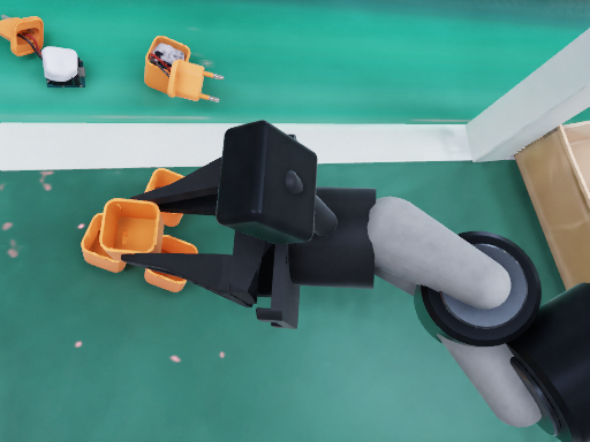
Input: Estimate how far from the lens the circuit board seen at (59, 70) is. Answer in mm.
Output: 432 millimeters from the camera.
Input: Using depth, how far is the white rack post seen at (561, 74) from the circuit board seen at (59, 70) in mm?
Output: Roughly 410 millimeters.
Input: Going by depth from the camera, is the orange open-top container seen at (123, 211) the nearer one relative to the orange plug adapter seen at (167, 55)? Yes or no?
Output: yes
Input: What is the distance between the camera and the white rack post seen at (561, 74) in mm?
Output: Somewhere near 445 millimeters.
